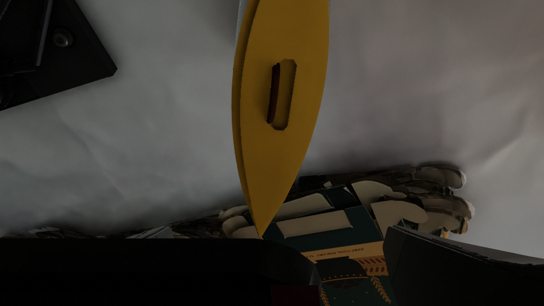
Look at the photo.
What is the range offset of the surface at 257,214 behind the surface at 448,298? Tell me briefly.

Close to 10.5 cm.

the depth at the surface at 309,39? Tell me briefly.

Around 15.8 cm.

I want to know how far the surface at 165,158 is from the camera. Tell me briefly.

The depth is 37.7 cm.

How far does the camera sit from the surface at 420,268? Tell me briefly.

11.5 cm from the camera.

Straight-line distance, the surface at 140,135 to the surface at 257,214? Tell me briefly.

The distance is about 19.3 cm.

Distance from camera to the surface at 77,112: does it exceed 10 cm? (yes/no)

yes

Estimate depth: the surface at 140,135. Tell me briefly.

It's about 36.2 cm away.

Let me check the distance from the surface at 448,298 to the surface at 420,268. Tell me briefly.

Straight line: 1.6 cm.

